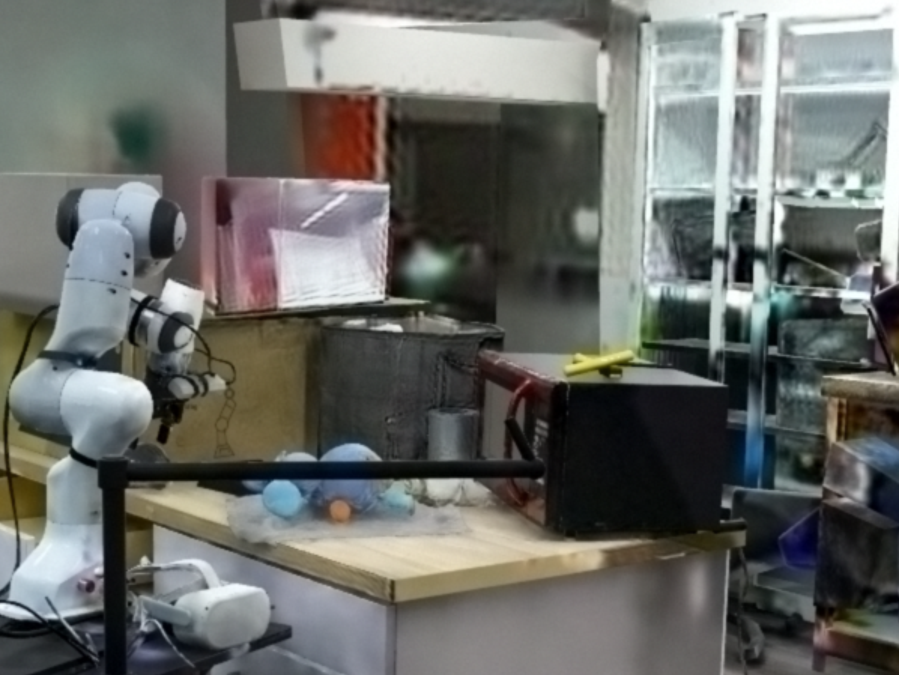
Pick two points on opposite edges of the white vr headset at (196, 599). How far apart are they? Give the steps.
Real size: about 13.9 cm
Edge pixels: (184, 643), (207, 563)
Size in pixels = sqrt((207 - 184)^2 + (643 - 563)^2) = 83 px
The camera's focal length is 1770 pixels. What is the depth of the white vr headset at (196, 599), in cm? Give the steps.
Distance = focal length * real size / size in pixels = 1770 * 13.9 / 83 = 296.4 cm
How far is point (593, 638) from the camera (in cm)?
314.1
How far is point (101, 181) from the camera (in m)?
3.649
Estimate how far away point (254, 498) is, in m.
3.432
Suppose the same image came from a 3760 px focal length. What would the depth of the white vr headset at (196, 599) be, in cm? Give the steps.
Distance = focal length * real size / size in pixels = 3760 * 13.9 / 83 = 629.7 cm
